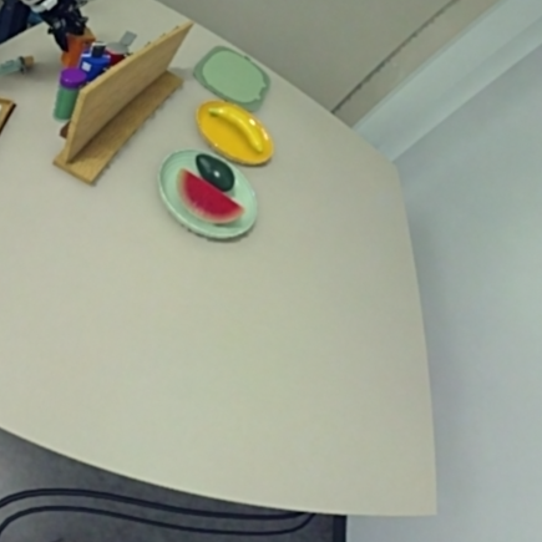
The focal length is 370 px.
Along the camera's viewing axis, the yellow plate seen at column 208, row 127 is 758 millimeters out.
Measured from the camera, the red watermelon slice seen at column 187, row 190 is 581 millimeters away.
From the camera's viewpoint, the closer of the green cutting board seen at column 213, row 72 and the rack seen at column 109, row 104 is the rack.
